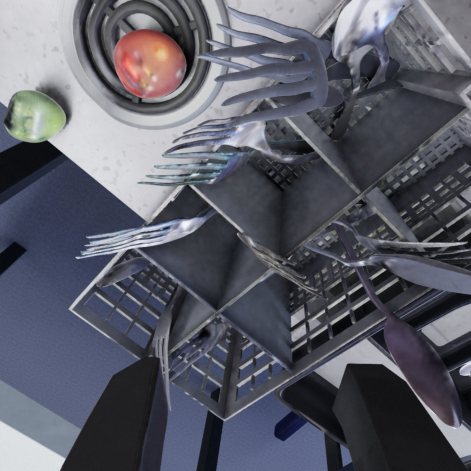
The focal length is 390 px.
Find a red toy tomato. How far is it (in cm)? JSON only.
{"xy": [149, 70], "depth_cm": 23.5}
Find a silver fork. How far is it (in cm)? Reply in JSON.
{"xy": [179, 230], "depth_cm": 22.9}
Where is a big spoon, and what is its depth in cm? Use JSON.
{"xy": [407, 341], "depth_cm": 19.8}
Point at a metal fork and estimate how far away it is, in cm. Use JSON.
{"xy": [316, 66], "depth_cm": 15.3}
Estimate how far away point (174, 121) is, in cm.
29.6
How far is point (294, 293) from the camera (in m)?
0.329
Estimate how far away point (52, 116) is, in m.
0.289
